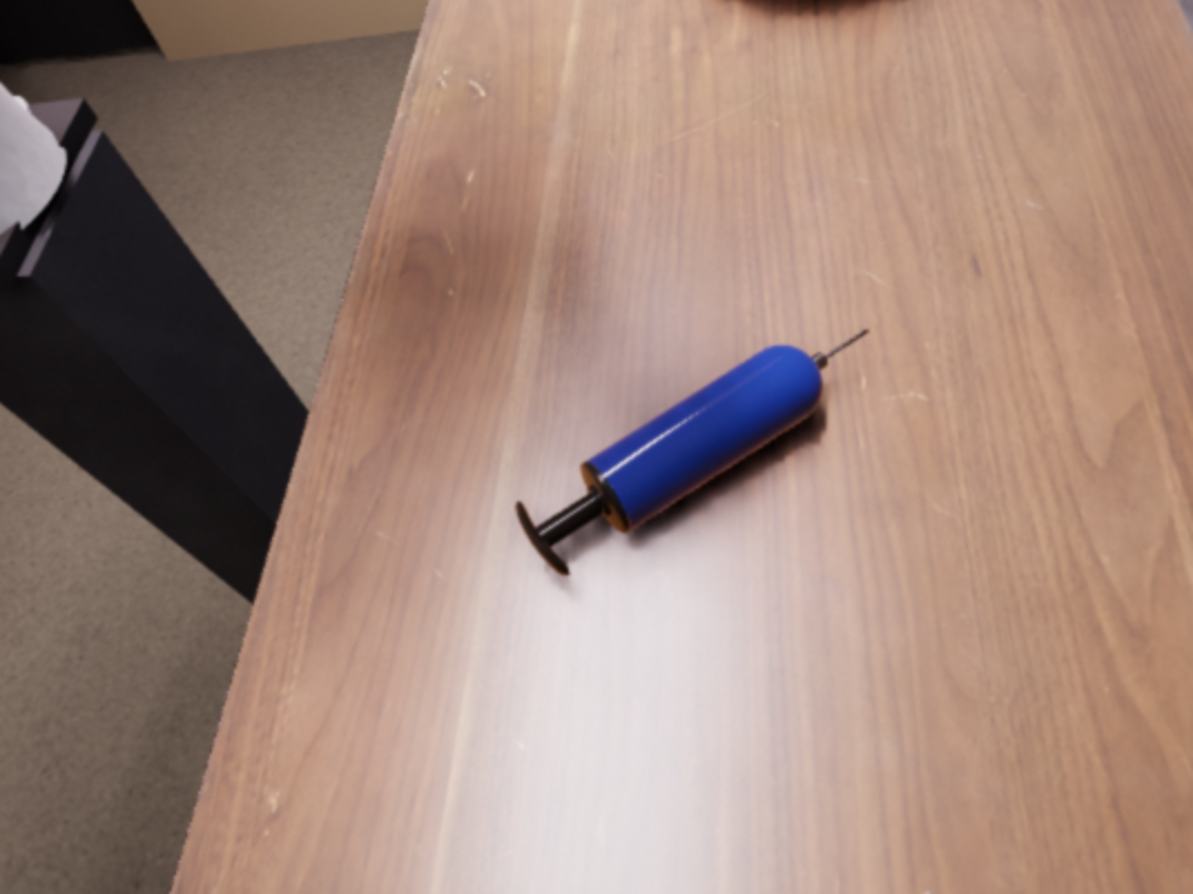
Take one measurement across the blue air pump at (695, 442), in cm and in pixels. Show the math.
Actual size: about 14.4 cm
Edges: (533, 545), (818, 366)
Apparent size = sqrt((818 - 533)^2 + (545 - 366)^2) = 337 px
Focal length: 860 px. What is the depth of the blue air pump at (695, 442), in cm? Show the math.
Distance = focal length * actual size / apparent size = 860 * 14.4 / 337 = 36.7 cm
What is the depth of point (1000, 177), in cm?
44.0
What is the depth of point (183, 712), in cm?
135.7
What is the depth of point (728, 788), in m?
0.32
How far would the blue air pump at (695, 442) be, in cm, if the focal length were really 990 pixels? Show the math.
Distance = focal length * actual size / apparent size = 990 * 14.4 / 337 = 42.3 cm
